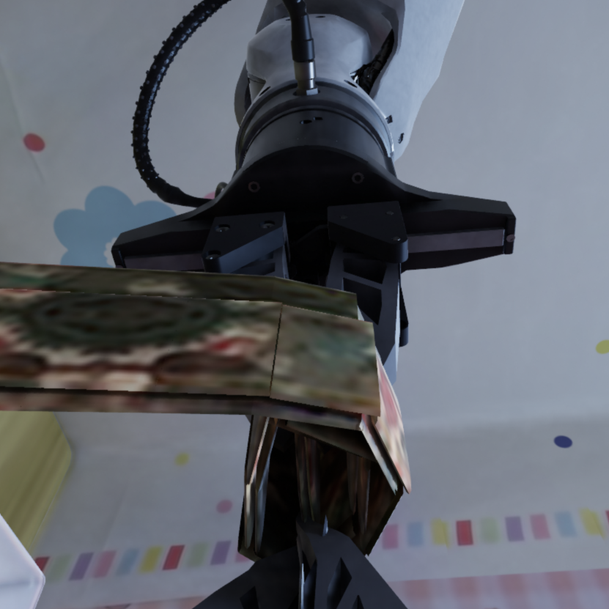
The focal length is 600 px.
(1) What's farther from the viewpoint: the spot at (49,100) or the spot at (126,316)?
Solution: spot at (49,100)
(2) What's farther from the viewpoint: the spot at (251,63) or the spot at (591,519)?
Solution: spot at (591,519)
(3) What's farther from the viewpoint: the spot at (294,144) or the spot at (91,182)?
Solution: spot at (91,182)
(4) From the viewpoint of this shot, is the spot at (148,322) under 20 centimeters away? Yes or no?
Solution: yes
